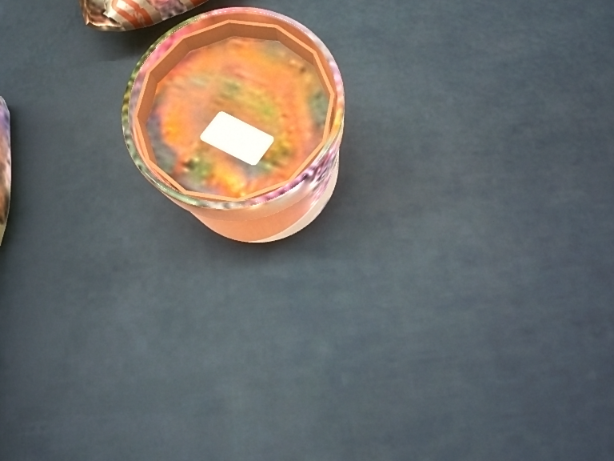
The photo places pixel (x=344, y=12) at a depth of 24.2 centimetres.
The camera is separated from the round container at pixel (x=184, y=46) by 17.2 centimetres.
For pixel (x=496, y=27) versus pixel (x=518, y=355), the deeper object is pixel (x=496, y=27).
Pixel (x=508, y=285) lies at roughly 20.0 centimetres from the camera.
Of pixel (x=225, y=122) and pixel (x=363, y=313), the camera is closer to pixel (x=225, y=122).
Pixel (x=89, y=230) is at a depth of 21.9 centimetres.
